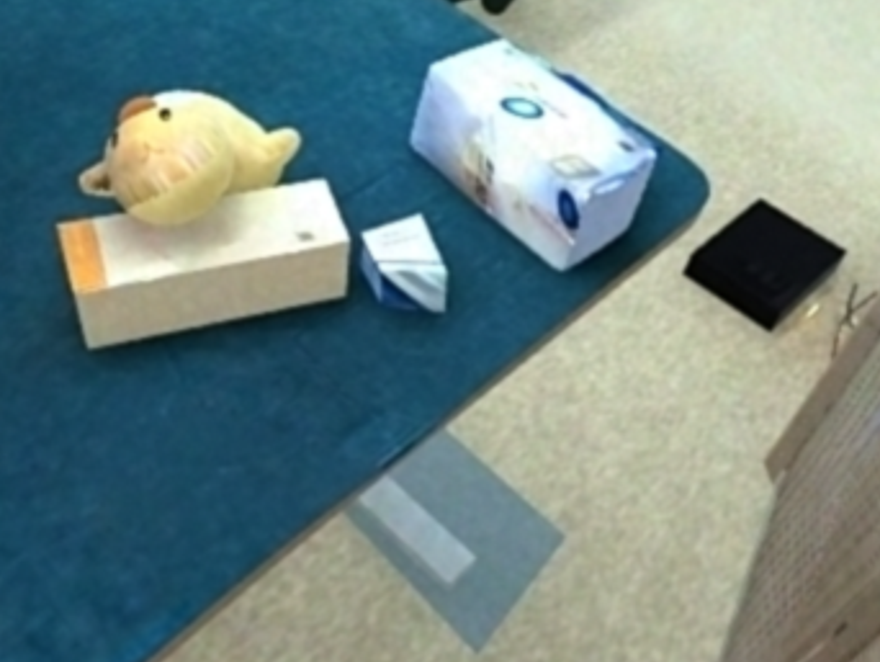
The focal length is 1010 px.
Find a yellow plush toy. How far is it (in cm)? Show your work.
Location: (165, 179)
Opposite edges: (113, 131), (255, 190)
Span in pixels = √((255 − 113)² + (190 − 131)²) = 154 px
True span ≈ 12.1 cm
Depth = focal length × true span / span in pixels = 1010 × 12.1 / 154 = 79.4 cm
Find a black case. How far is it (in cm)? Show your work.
Location: (752, 245)
Opposite edges: (718, 231), (810, 293)
Span in pixels = √((810 − 718)² + (293 − 231)²) = 111 px
True span ≈ 20.4 cm
Depth = focal length × true span / span in pixels = 1010 × 20.4 / 111 = 185.6 cm
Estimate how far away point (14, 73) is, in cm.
97.9
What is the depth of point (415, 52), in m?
1.081
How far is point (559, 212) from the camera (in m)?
0.857
